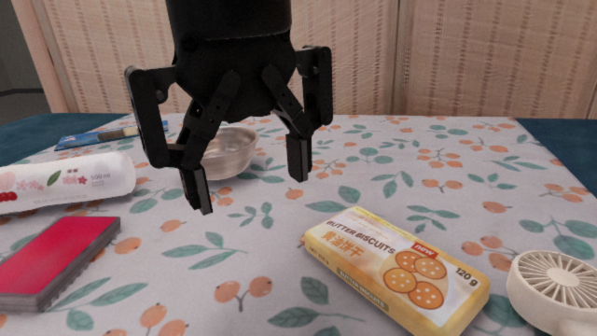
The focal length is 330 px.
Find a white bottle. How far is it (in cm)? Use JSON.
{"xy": [34, 189], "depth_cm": 41.1}
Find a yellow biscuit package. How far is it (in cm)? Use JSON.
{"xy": [433, 306], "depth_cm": 23.3}
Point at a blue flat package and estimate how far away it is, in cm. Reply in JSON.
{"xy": [74, 142], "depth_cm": 67.3}
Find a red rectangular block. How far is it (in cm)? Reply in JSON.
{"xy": [45, 264], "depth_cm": 31.4}
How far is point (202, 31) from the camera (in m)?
0.18
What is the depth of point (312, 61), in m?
0.24
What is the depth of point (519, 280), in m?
0.24
